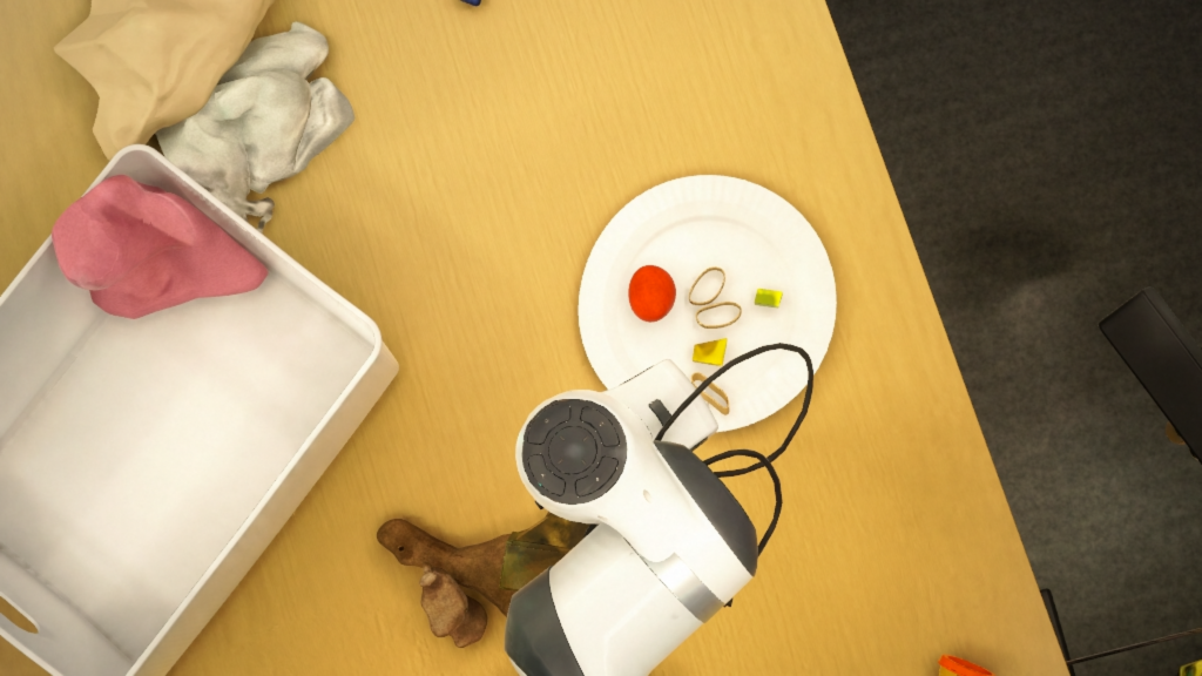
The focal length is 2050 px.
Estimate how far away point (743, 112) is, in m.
1.836
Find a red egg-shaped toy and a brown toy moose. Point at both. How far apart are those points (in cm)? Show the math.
Red egg-shaped toy: pixel (646, 304), depth: about 177.1 cm
Brown toy moose: pixel (450, 616), depth: about 174.3 cm
Offset across the image: about 31.4 cm
Depth offset = 177.1 - 174.3 = 2.8 cm
Total distance = sqrt(offset across the image^2 + depth offset^2) = sqrt(31.4^2 + 2.8^2) = 31.5 cm
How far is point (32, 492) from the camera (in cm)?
182.4
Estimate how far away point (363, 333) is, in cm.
179.6
